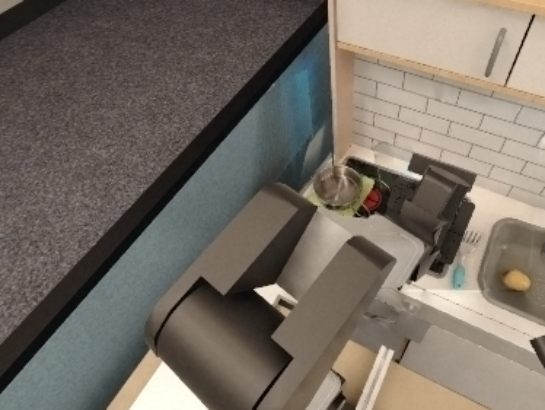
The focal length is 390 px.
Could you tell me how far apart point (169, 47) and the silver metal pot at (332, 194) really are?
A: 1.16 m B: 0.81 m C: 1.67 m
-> C: 1.67 m
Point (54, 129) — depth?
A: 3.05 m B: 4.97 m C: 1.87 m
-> C: 1.87 m
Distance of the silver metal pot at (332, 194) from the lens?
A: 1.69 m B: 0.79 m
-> B: 0.79 m
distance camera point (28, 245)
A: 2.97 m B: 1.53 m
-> B: 1.53 m
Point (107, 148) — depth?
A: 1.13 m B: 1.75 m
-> B: 1.75 m
